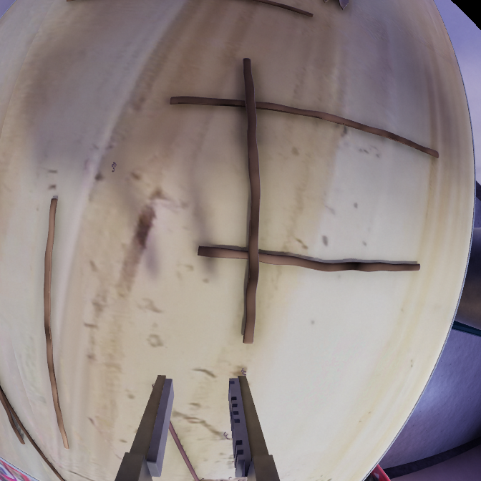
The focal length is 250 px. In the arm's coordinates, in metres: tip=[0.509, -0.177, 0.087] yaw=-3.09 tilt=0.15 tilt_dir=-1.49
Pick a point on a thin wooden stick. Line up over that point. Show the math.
Thin wooden stick: pixel (179, 446)
Spot straight below the gripper: (204, 345)
Error right in the image ≈ -0.020 m
Error up in the image ≈ -0.085 m
Image right, in the arm's axes = (cos(yaw), sin(yaw)) = (cos(-3.09), sin(-3.09)) = (-0.999, -0.052)
Image up, in the arm's axes = (-sin(yaw), cos(yaw)) = (0.052, -0.999)
Move = error right * image right + error up * image up = -0.020 * (-0.999, -0.052) + (-0.085) * (0.052, -0.999) = (0.016, 0.086) m
New position = tip + move = (0.509, -0.177) + (0.016, 0.086) = (0.525, -0.091) m
Length of the move = sqrt(0.016^2 + 0.086^2) = 0.087 m
Lined up before the move (within 0.02 m)? 0.087 >= 0.02, so no
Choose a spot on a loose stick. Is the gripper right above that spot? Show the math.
Loose stick: pixel (49, 245)
Spot straight below the gripper: (204, 345)
Error right in the image ≈ -0.103 m
Error up in the image ≈ 0.065 m
Image right, in the arm's axes = (cos(yaw), sin(yaw)) = (cos(-3.09), sin(-3.09)) = (-0.999, -0.052)
Image up, in the arm's axes = (-sin(yaw), cos(yaw)) = (0.052, -0.999)
Move = error right * image right + error up * image up = -0.103 * (-0.999, -0.052) + 0.065 * (0.052, -0.999) = (0.106, -0.060) m
New position = tip + move = (0.509, -0.177) + (0.106, -0.060) = (0.615, -0.237) m
Length of the move = sqrt(0.106^2 + (-0.060)^2) = 0.122 m
Lined up (within 0.02 m)? 0.122 >= 0.02, so no
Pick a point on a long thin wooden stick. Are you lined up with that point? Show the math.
Long thin wooden stick: pixel (338, 121)
Spot straight below the gripper: (204, 345)
Error right in the image ≈ 0.092 m
Error up in the image ≈ 0.149 m
Image right, in the arm's axes = (cos(yaw), sin(yaw)) = (cos(-3.09), sin(-3.09)) = (-0.999, -0.052)
Image up, in the arm's axes = (-sin(yaw), cos(yaw)) = (0.052, -0.999)
Move = error right * image right + error up * image up = 0.092 * (-0.999, -0.052) + 0.149 * (0.052, -0.999) = (-0.084, -0.154) m
New position = tip + move = (0.509, -0.177) + (-0.084, -0.154) = (0.425, -0.331) m
Length of the move = sqrt((-0.084)^2 + (-0.154)^2) = 0.175 m
Lined up (within 0.02 m)? 0.175 >= 0.02, so no
